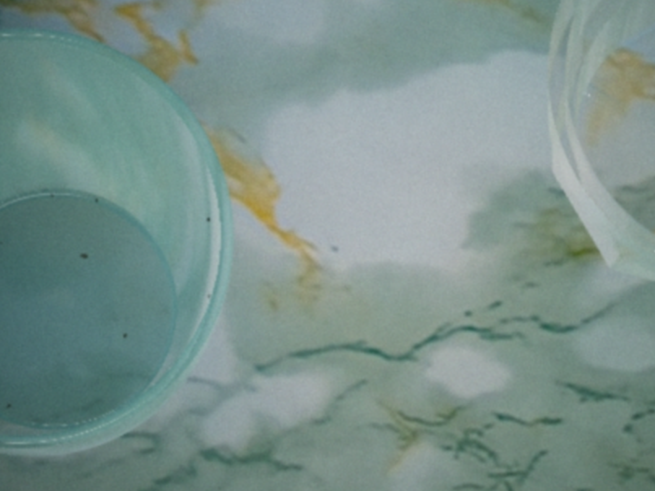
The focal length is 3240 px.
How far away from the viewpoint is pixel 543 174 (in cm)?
72.7

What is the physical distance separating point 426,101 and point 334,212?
1.29 inches

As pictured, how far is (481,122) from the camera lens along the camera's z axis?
0.728m

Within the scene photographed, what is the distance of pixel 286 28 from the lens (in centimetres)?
73.0

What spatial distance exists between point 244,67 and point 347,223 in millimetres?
42

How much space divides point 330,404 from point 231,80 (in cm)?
7.6

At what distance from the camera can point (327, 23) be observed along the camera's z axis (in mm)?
730

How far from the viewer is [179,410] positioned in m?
0.717

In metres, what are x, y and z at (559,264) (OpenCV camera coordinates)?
(0.052, 0.004, 0.724)

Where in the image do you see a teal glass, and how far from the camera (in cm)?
[30, 319], 71.3 cm

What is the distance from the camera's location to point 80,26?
72.9cm

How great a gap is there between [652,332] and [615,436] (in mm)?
25

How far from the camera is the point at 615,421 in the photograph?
0.719 metres

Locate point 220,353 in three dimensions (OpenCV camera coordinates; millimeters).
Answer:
(-24, 24, 719)

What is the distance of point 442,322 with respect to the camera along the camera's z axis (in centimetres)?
72.1
